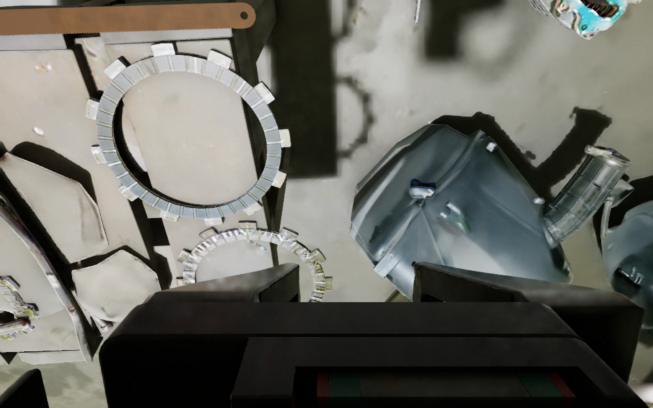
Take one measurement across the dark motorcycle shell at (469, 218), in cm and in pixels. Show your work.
True size ≈ 28.6 cm
Endpoints: (353, 202), (574, 233)
Size in the image = √((574 − 353)² + (233 − 202)²) = 223 px
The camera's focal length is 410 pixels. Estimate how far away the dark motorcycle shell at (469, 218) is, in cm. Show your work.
Distance from the camera = focal length × true size ÷ size in the image = 410 × 28.6 ÷ 223 = 52.6 cm
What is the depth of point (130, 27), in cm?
21.4
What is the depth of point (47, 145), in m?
0.252
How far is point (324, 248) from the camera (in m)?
0.726
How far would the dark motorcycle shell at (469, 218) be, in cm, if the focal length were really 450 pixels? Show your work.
Distance from the camera = focal length × true size ÷ size in the image = 450 × 28.6 ÷ 223 = 57.7 cm
